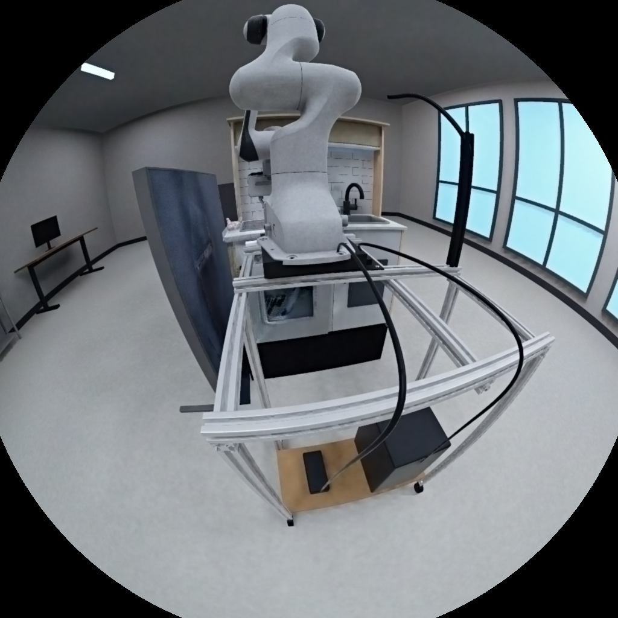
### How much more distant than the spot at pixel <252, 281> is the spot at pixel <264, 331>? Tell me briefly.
by 0.538 meters

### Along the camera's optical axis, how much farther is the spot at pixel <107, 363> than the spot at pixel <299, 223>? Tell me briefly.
The spot at pixel <107, 363> is farther by 0.728 meters.

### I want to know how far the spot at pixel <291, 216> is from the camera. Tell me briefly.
Somewhere near 0.340 meters.

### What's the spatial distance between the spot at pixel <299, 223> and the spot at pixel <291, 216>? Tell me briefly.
0.018 meters or so.

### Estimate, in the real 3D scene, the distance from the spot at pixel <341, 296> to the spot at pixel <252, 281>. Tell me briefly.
I'd say 0.574 meters.

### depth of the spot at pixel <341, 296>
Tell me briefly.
Close to 0.890 meters.

